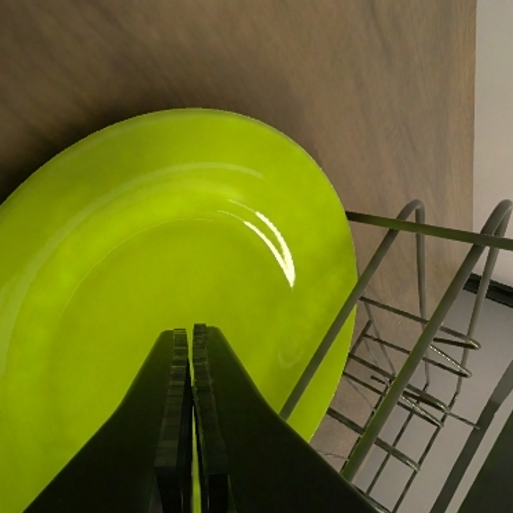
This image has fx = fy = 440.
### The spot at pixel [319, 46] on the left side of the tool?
No

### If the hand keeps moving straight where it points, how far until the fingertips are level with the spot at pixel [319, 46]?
Roughly 119 millimeters ahead of the tips.

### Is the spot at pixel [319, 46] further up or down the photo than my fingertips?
In the photo, the spot at pixel [319, 46] appears further up.

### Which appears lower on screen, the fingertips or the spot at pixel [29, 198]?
The fingertips are lower in the image.

